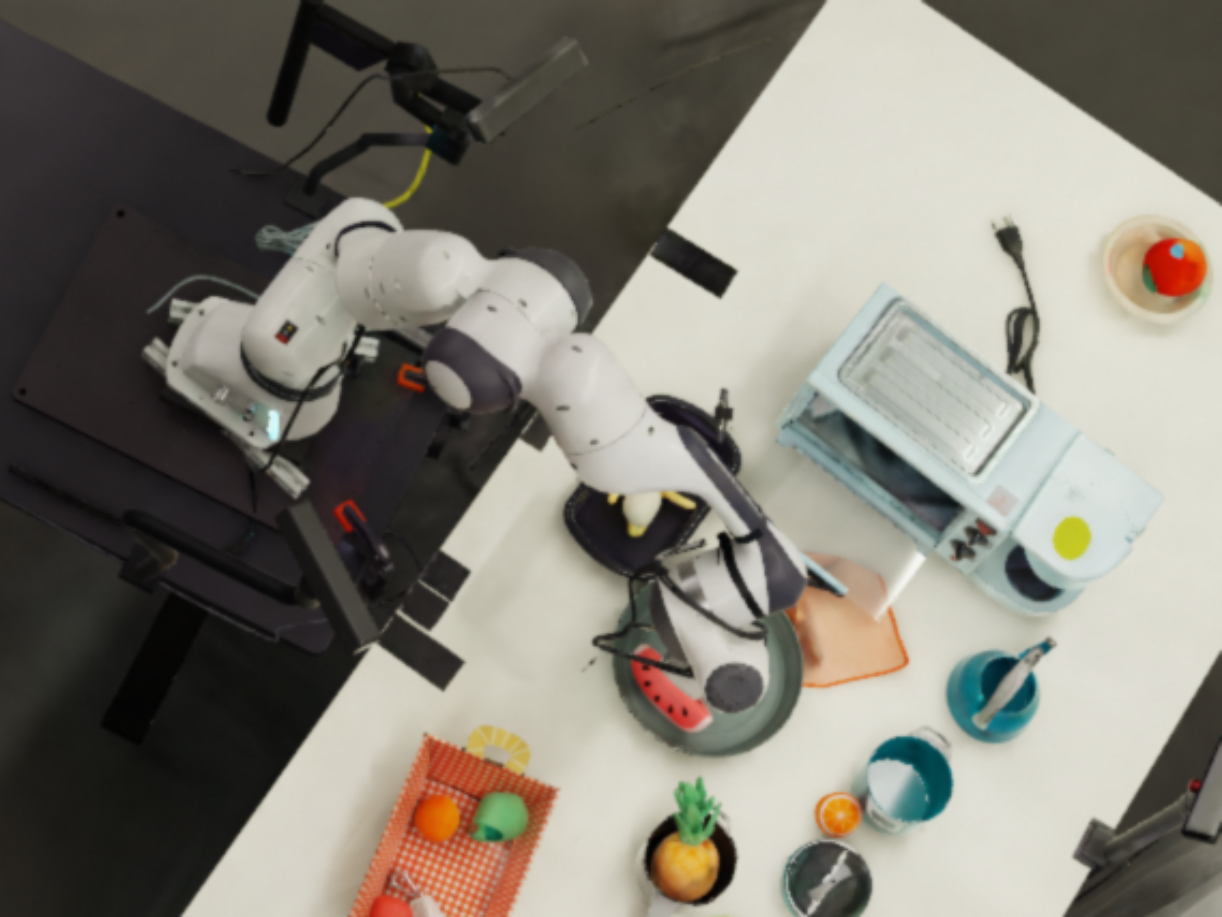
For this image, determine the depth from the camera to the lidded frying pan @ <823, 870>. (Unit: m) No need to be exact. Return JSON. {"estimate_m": 4.3}
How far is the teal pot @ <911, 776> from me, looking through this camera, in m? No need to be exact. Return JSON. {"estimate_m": 4.4}
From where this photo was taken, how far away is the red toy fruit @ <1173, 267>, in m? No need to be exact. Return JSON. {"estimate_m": 4.7}
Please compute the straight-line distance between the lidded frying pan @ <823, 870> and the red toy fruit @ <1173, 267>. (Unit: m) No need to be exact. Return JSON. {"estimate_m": 1.0}
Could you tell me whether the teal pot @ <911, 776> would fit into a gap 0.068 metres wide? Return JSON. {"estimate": false}
